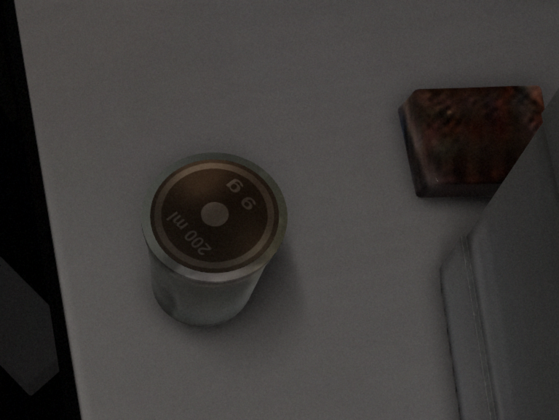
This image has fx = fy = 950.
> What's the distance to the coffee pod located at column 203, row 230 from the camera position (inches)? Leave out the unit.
11.0
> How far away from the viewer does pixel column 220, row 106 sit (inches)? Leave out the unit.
14.1
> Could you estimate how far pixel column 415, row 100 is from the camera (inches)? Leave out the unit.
13.9
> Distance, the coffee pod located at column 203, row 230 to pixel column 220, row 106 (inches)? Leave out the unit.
3.5
